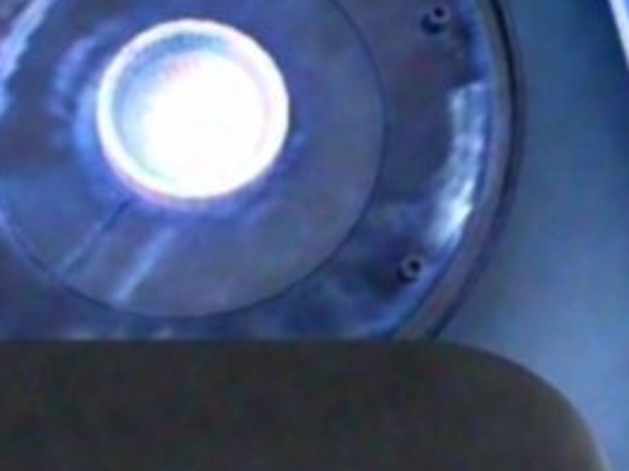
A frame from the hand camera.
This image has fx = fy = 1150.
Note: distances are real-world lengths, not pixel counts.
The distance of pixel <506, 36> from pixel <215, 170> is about 2 inches.
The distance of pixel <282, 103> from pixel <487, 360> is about 7 inches.
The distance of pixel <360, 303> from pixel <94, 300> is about 2 inches.
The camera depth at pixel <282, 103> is 8 inches.
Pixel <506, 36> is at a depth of 8 inches.
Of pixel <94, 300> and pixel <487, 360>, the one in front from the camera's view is pixel <487, 360>.
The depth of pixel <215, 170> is 8 inches.
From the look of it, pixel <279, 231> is 8 inches from the camera.
